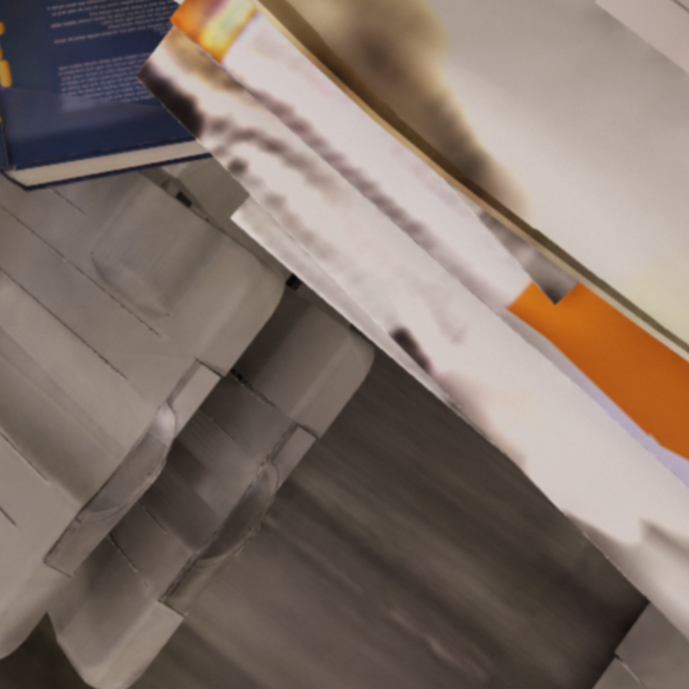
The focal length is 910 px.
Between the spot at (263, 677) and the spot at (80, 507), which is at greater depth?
The spot at (263, 677).
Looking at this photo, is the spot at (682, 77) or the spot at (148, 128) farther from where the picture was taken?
The spot at (148, 128).
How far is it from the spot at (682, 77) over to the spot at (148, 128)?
482 millimetres.
